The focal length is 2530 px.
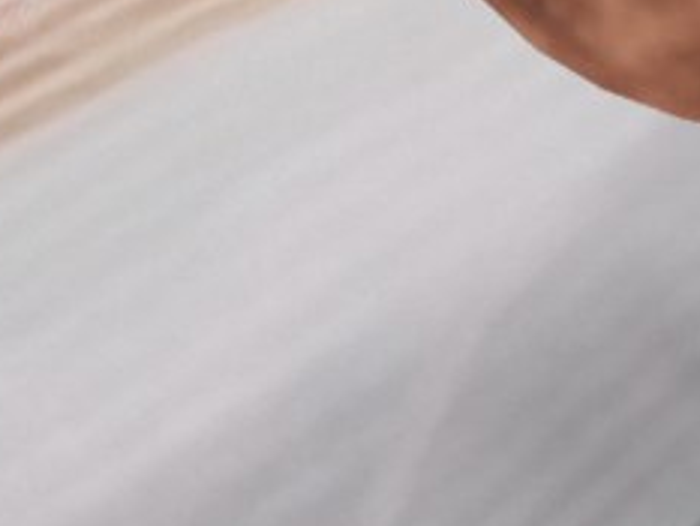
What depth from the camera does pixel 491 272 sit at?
15.92 inches

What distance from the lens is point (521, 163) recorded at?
423mm

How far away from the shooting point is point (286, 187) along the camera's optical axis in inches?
16.47

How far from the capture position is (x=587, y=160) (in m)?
0.423

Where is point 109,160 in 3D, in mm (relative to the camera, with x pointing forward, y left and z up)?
(424, 40, 17)

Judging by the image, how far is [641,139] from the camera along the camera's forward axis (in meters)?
0.427

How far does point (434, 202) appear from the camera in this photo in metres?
0.416

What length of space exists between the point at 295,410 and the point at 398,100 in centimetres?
7.1

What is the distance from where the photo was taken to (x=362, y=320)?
39.8 centimetres

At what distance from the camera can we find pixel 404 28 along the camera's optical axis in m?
0.448

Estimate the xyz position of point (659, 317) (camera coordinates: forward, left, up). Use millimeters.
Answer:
(398, -49, -9)

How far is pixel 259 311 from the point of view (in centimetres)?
40.0

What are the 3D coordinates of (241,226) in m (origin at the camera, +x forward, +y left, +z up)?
(0.413, 0.017, 0.006)
